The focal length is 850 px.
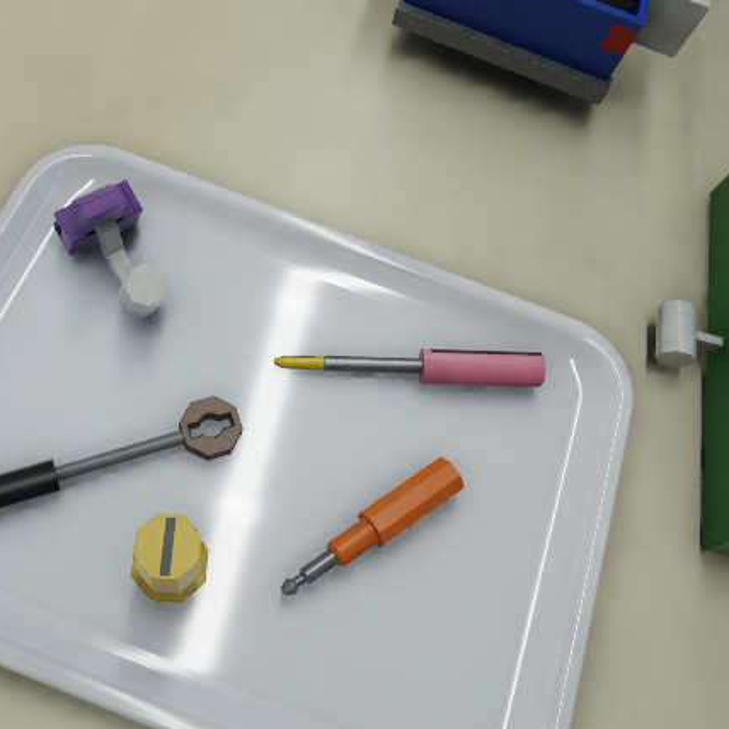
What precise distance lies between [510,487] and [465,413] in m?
0.033

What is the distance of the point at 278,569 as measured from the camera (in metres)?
0.303

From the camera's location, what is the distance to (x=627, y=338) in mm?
371

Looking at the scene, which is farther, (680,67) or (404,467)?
(680,67)

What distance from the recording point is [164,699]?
27.5cm

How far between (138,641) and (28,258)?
0.505ft

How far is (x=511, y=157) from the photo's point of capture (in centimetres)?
39.7

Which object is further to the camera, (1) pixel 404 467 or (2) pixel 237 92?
(2) pixel 237 92

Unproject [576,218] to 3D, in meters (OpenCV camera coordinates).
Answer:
(0.095, -0.066, 0.390)

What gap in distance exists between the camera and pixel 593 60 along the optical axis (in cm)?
37.7

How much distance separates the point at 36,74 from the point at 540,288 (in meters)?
0.244

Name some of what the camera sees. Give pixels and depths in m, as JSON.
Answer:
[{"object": "screw", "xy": [157, 559], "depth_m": 0.246}, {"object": "latch", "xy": [106, 201], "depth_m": 0.298}]

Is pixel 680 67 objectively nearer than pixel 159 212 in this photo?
No

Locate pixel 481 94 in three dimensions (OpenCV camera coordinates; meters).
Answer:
(0.056, -0.130, 0.409)

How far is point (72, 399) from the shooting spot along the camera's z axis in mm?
312

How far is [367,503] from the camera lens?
31.8 centimetres

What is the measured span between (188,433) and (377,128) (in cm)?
17.2

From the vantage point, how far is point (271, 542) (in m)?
0.306
